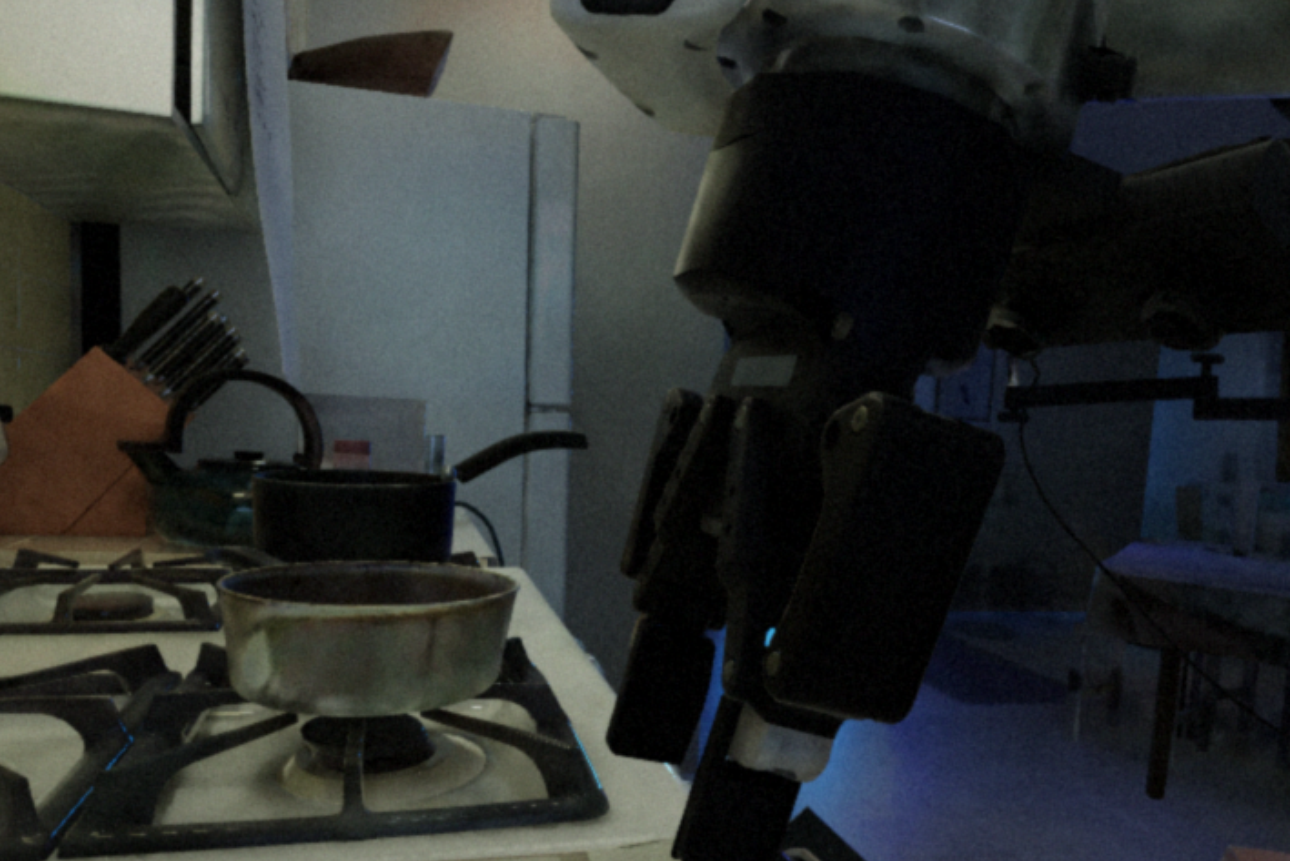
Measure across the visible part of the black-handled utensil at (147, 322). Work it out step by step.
Physical span ≈ 10.8 cm
Opposite edges: (111, 358), (181, 290)
Apparent span = √((181 - 111)² + (358 - 290)²) = 98 px
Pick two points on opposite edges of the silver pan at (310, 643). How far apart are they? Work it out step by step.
Physical span ≈ 14.1 cm
Opposite edges: (223, 626), (503, 650)
Apparent span = √((503 - 223)² + (650 - 626)²) = 281 px
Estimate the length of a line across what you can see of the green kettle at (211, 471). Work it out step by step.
Physical span ≈ 21.8 cm
Opposite edges: (151, 522), (303, 395)
Apparent span = √((303 - 151)² + (522 - 395)²) = 198 px
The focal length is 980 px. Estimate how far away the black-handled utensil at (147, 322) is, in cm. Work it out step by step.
Distance from the camera = focal length × physical span / apparent span = 980 × 10.8 / 98 = 108.0 cm
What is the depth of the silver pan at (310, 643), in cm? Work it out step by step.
Distance from the camera = focal length × physical span / apparent span = 980 × 14.1 / 281 = 49.2 cm
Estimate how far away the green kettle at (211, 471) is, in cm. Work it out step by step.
Distance from the camera = focal length × physical span / apparent span = 980 × 21.8 / 198 = 107.9 cm
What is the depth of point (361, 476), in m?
1.010
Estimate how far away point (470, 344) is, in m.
1.809
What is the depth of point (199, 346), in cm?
118.9
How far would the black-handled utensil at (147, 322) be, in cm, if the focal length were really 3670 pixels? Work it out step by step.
Distance from the camera = focal length × physical span / apparent span = 3670 × 10.8 / 98 = 404.4 cm
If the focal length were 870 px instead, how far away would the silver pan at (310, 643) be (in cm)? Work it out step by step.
Distance from the camera = focal length × physical span / apparent span = 870 × 14.1 / 281 = 43.7 cm
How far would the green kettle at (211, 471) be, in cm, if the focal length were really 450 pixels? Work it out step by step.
Distance from the camera = focal length × physical span / apparent span = 450 × 21.8 / 198 = 49.5 cm
